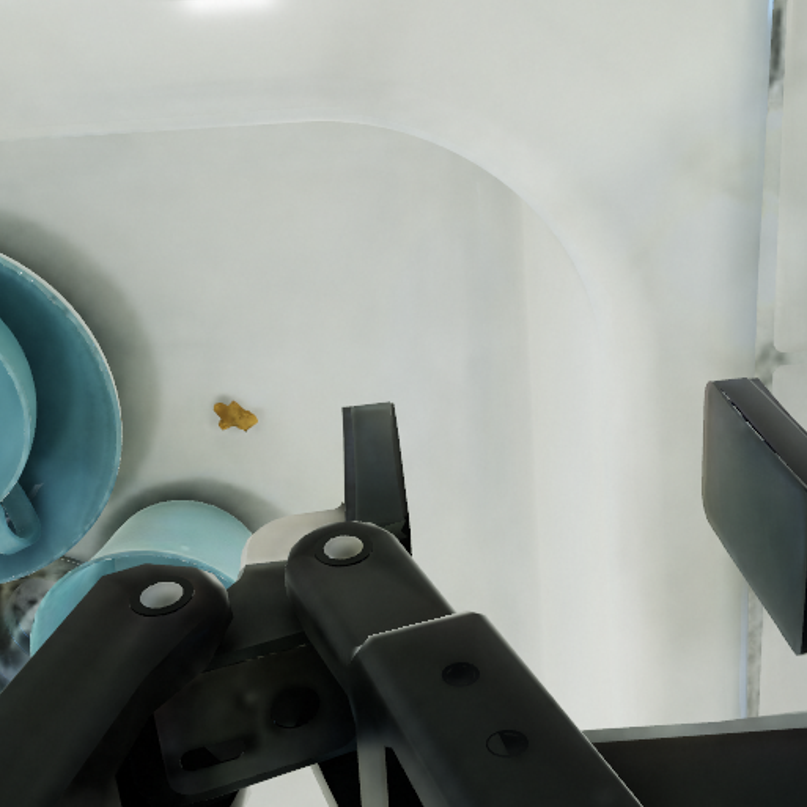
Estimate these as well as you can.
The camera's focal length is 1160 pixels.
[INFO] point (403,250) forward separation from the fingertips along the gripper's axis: 0.277 m
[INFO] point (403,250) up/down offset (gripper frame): 0.047 m down
